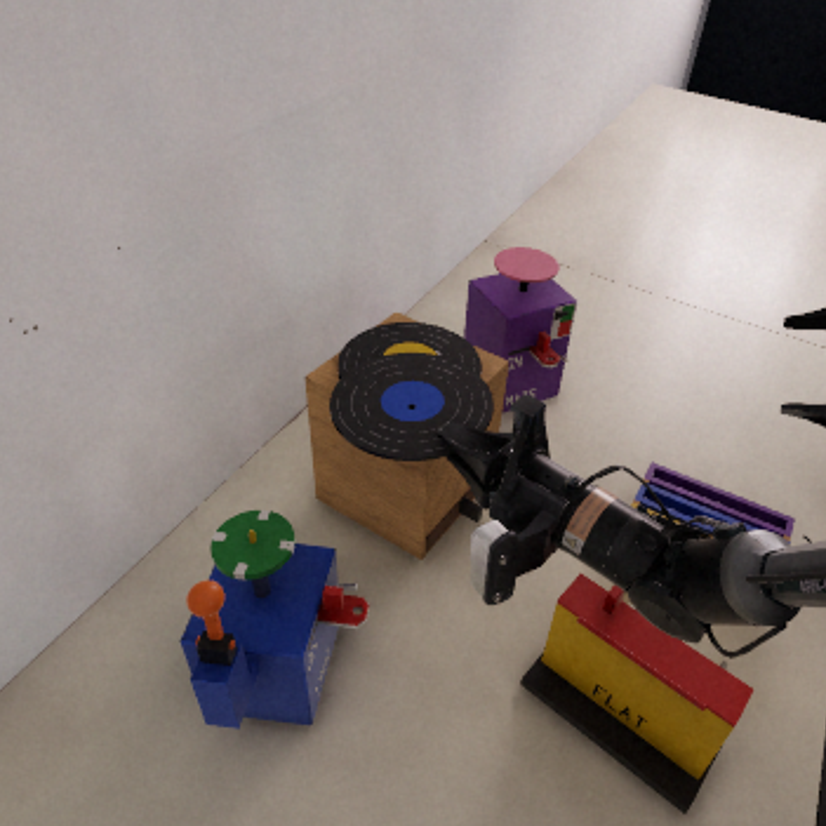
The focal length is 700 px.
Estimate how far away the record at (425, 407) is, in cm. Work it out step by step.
Actual size: about 14.9 cm
Edges: (330, 407), (494, 407)
Apparent size = 494 - 330 = 164 px
Distance = focal length * actual size / apparent size = 700 * 14.9 / 164 = 63.6 cm
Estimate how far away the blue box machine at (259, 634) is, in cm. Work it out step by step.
Actual size: about 16.2 cm
Edges: (213, 724), (307, 543)
Apparent size = sqrt((307 - 213)^2 + (724 - 543)^2) = 204 px
Distance = focal length * actual size / apparent size = 700 * 16.2 / 204 = 55.6 cm
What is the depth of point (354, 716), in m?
0.644
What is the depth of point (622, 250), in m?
1.391
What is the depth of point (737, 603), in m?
0.417
